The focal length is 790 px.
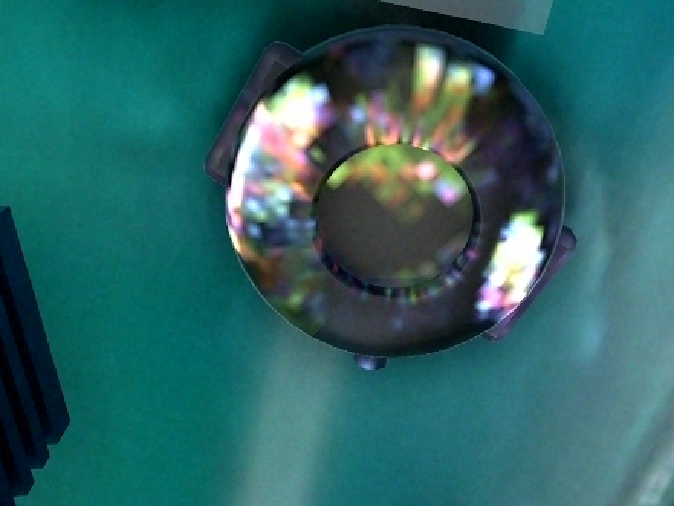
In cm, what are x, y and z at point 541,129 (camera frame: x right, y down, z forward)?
(2.5, -1.5, 9.8)

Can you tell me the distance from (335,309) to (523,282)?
0.025m

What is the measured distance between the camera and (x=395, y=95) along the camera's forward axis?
0.095 m

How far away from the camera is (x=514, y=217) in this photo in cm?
10.0

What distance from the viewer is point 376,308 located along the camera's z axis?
0.346 feet

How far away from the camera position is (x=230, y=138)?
0.103 m

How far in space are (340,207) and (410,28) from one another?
2.3cm

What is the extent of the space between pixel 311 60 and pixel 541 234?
0.036m

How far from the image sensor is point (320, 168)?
0.323 feet

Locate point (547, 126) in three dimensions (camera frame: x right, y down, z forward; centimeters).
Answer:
(2.6, -1.6, 9.9)

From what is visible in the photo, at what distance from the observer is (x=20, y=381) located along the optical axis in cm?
7.4

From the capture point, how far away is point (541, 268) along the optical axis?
10.5 centimetres

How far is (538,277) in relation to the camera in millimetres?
106

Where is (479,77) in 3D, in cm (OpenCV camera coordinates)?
(1.7, -2.1, 9.5)

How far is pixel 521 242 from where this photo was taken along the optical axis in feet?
0.333
